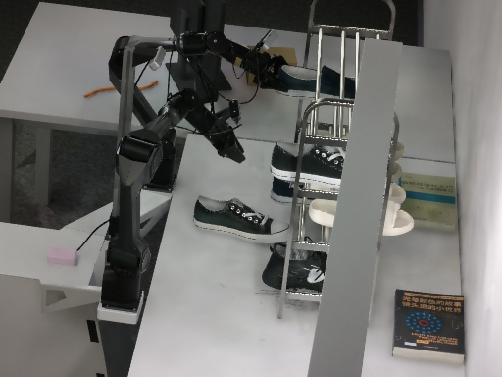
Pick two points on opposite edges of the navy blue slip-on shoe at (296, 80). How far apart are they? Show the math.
Physical size ≈ 9.1 cm
Endpoints: (294, 99), (298, 65)
Apparent size = sqrt((298 - 294)^2 + (99 - 65)^2) = 34 px
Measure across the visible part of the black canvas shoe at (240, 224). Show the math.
Physical size ≈ 8.9 cm
Endpoints: (237, 237), (245, 205)
Apparent size = sqrt((245 - 237)^2 + (237 - 205)^2) = 33 px
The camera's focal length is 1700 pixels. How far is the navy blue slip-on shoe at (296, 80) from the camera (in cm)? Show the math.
Distance = focal length * physical size / apparent size = 1700 * 9.1 / 34 = 455.0 cm
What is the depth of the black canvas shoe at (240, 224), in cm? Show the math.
Distance = focal length * physical size / apparent size = 1700 * 8.9 / 33 = 458.5 cm
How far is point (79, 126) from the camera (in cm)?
512.1
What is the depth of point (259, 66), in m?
4.499
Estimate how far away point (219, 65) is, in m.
5.065
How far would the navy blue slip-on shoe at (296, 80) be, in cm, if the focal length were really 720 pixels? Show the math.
Distance = focal length * physical size / apparent size = 720 * 9.1 / 34 = 192.7 cm
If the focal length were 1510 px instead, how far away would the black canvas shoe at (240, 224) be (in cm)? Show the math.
Distance = focal length * physical size / apparent size = 1510 * 8.9 / 33 = 407.2 cm
